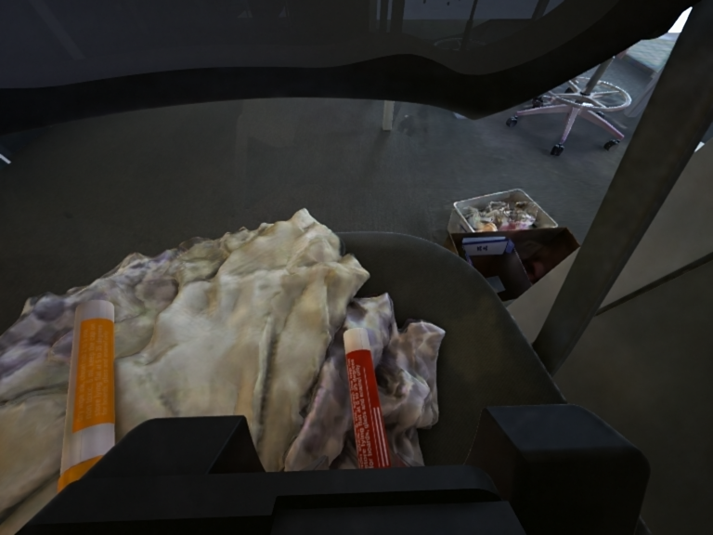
**Question:** What is the distance between the camera and the red marker at pixel [367, 452]?
**Answer:** 12.5 centimetres

**Question:** Does the spot at [589, 197] appear closer to the camera than the orange marker at pixel [86, 385] in this picture?
**Answer:** no

**Question:** Could you tell me how far apart the spot at [605, 291] and the orange marker at pixel [86, 385] really are?
**Answer:** 32.3 centimetres

**Question:** I need the actual distance from the red marker at pixel [367, 452] to the spot at [491, 218], not the on-screen one.
**Answer:** 124.0 centimetres

